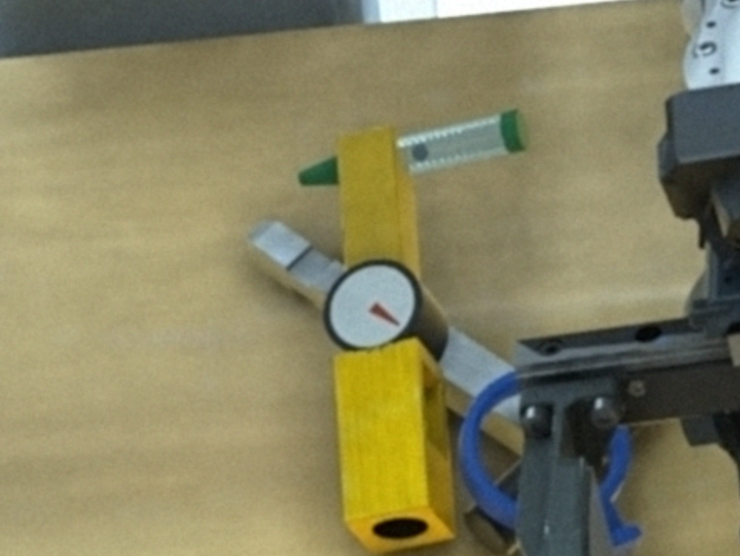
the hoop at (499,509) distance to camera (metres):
1.4
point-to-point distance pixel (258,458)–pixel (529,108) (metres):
0.1
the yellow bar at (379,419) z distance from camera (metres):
1.5
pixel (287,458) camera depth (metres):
1.5
